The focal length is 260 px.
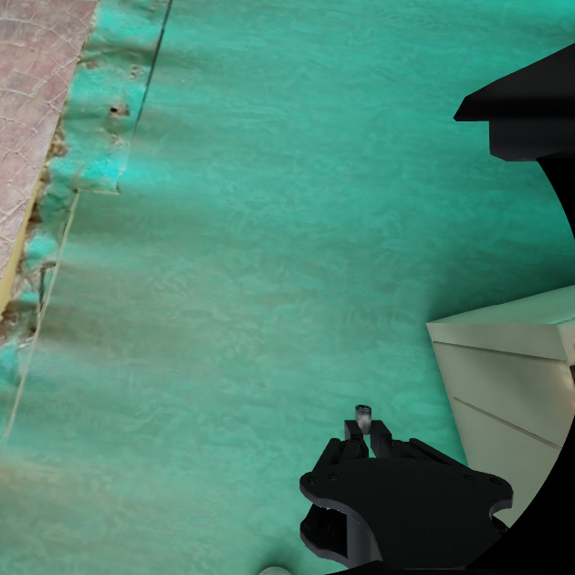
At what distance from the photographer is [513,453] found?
0.534 feet

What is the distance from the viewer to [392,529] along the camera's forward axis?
0.298 feet

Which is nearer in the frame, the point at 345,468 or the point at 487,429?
the point at 345,468

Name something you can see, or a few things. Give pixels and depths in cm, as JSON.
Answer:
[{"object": "grey socket", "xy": [363, 423], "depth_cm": 17.5}]

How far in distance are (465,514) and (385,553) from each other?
38mm

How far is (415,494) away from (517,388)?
0.301 feet

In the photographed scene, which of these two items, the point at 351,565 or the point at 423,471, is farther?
the point at 423,471

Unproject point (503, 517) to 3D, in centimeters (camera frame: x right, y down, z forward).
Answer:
(15.2, 16.2, 18.6)

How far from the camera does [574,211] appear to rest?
0.01 meters

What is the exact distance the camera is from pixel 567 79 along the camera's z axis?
12mm

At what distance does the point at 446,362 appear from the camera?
0.702 feet

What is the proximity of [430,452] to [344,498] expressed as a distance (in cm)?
6.6

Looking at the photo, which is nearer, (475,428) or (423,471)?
(423,471)

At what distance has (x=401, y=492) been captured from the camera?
10.8 cm

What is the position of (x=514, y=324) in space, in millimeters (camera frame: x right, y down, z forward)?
(122, 20, 142)

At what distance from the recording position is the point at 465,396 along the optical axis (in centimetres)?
19.9

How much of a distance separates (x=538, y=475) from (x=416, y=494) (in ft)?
0.32

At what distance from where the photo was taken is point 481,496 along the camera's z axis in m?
0.11
